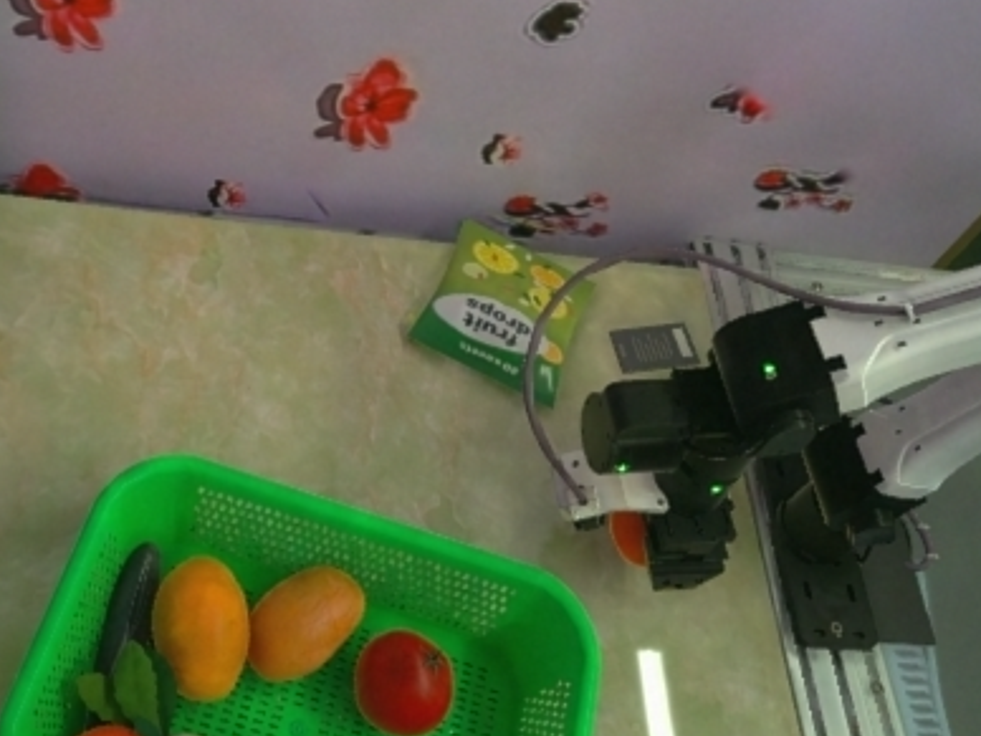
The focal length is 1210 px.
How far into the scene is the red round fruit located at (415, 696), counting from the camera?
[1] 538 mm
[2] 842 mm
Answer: 2
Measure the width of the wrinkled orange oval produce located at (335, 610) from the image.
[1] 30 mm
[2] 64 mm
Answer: 2
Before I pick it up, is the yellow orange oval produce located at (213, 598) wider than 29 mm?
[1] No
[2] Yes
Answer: 2
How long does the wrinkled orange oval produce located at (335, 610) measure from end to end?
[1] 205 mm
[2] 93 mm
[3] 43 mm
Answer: 2
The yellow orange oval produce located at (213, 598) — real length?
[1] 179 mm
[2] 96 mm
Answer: 2
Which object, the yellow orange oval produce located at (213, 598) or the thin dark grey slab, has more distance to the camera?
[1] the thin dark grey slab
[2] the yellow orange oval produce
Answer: 1
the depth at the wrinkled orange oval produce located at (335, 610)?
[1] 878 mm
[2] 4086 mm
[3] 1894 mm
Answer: 1
